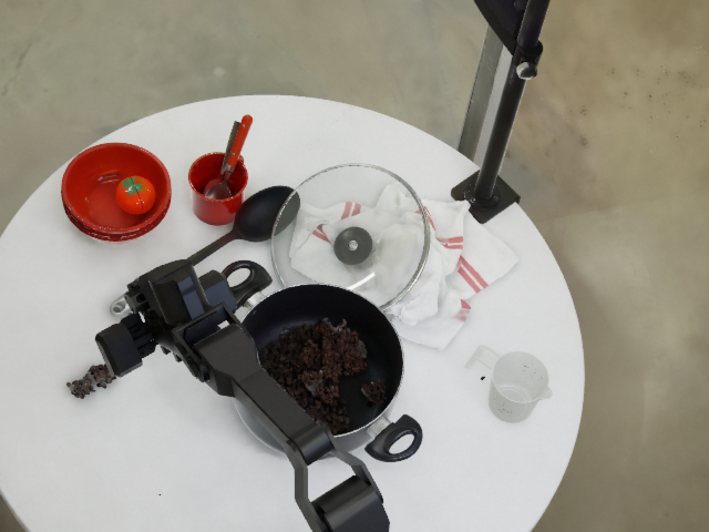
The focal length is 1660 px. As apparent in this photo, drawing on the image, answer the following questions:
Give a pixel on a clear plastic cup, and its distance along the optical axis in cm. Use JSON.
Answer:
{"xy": [519, 386], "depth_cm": 244.0}

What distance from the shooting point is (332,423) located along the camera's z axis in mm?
2378

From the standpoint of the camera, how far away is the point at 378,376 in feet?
7.959

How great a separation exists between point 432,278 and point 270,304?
252mm

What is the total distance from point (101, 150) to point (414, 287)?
20.36 inches

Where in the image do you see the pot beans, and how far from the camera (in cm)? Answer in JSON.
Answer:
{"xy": [286, 359], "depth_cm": 241.4}

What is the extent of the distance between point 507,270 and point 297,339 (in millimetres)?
351

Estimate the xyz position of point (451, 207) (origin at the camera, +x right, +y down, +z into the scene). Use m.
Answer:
(0.151, -0.090, 2.575)

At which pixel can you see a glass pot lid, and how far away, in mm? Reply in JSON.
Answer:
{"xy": [383, 245], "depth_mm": 2488}

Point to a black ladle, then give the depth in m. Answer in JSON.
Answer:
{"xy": [259, 221], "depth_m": 2.544}

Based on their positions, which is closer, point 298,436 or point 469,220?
point 298,436

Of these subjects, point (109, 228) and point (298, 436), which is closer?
point (298, 436)

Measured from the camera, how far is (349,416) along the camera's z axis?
2390 millimetres

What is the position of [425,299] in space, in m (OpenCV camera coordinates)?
(0.105, 0.050, 2.442)

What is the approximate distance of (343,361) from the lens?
2421 mm

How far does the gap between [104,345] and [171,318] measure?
12.3 cm

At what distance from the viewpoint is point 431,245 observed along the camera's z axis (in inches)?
97.64

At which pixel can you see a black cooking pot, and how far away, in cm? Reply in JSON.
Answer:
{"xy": [377, 338], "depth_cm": 242.2}

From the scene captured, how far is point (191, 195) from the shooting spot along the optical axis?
252.6 cm

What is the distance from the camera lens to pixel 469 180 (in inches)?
102.98

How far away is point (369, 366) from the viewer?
243.4 centimetres

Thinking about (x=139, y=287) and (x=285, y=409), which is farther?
(x=139, y=287)
